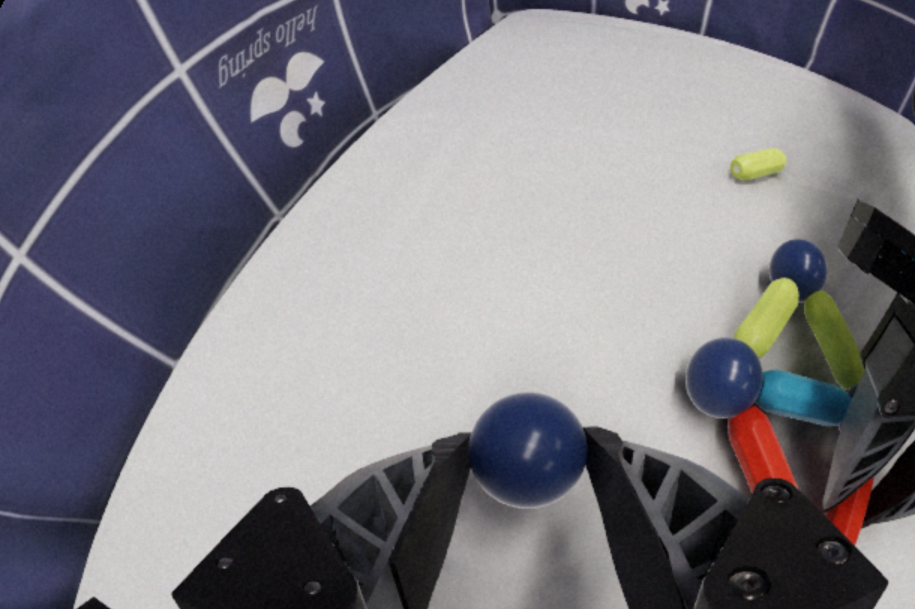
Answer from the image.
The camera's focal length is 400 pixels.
Q1. Say the depth of the light blue stick at (795, 390).
A1. 5.4 inches

Q2. i wonder if the dark blue ball at (536, 458) is wider than 2.8 inches
True or false?
A2. false

Q3. Give me the range from the camera to the dark blue ball at (536, 458).
A3. 3.8 inches

Q4. Work out how far the red stick at (752, 446) is from the camera's viewpoint.
A4. 5.3 inches

Q5. Estimate the camera's range to the yellow-green stick at (828, 333).
A5. 6.0 inches

